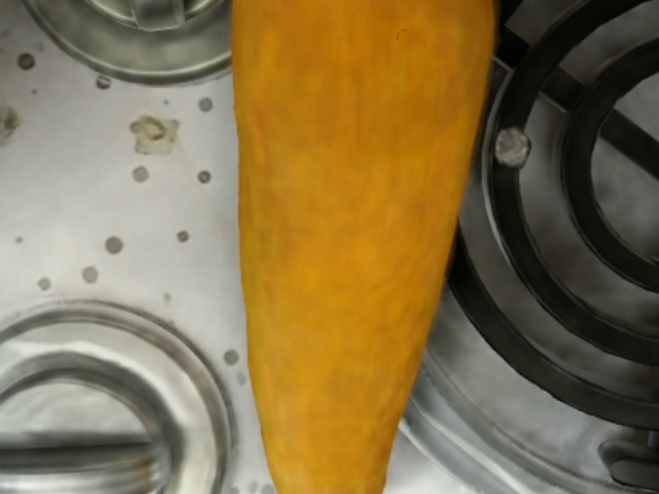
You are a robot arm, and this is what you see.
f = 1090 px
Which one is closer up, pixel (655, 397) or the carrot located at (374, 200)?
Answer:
the carrot located at (374, 200)
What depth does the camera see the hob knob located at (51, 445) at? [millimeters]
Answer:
194 mm
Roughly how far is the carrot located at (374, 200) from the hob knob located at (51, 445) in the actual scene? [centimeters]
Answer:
8.1 cm
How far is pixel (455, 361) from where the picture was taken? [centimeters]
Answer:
19.5 cm
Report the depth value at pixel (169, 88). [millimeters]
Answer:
198 mm
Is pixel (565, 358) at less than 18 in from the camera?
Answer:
yes
